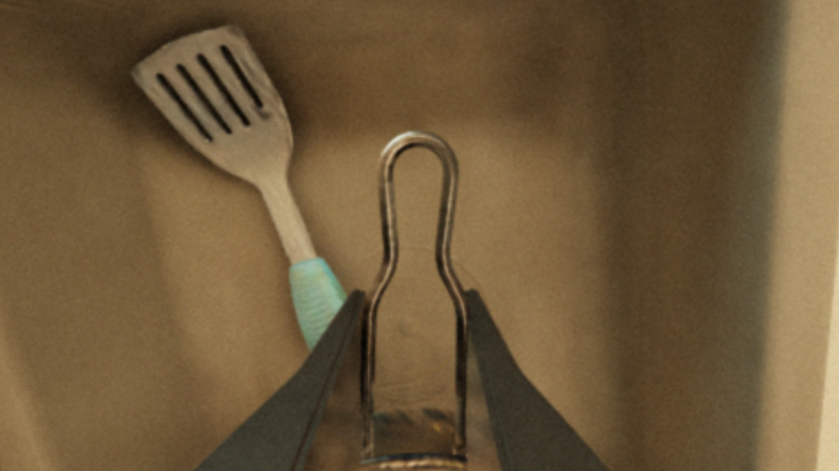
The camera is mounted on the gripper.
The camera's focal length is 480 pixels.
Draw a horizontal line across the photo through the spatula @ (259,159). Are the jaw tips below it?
Yes.

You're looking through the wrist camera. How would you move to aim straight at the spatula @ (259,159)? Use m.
In the plane at right angles to the fingers, the tool must move to align with the spatula by 0.054 meters left and 0.018 meters up.

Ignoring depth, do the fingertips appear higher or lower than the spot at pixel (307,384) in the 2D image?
The fingertips are higher in the 2D image.

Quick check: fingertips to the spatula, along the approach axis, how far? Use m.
The approach depth from the fingertips to the spatula is about 0.067 meters.

